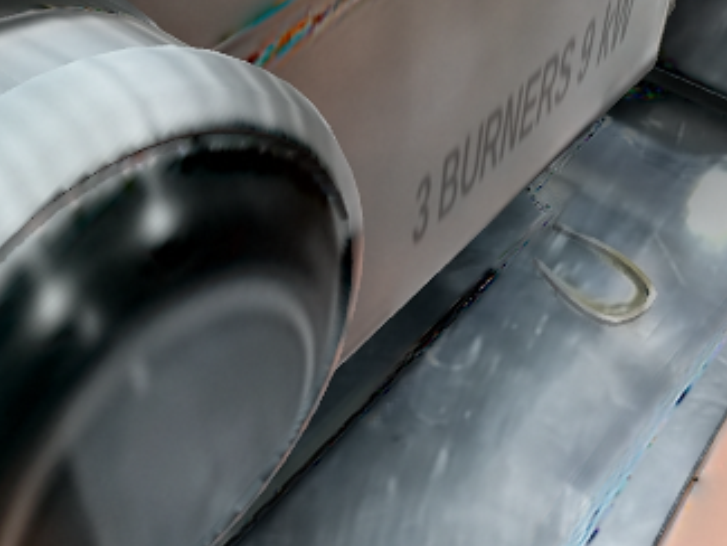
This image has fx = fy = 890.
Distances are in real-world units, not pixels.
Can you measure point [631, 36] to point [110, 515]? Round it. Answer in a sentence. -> My estimate is 8 inches.
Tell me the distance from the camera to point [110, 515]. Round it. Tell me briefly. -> 4 inches from the camera.
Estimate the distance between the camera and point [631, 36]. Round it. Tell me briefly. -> Estimated at 10 inches.
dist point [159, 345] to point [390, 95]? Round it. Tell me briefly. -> 3 inches or so.
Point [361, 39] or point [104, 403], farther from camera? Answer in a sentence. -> Point [361, 39] sits farther back.
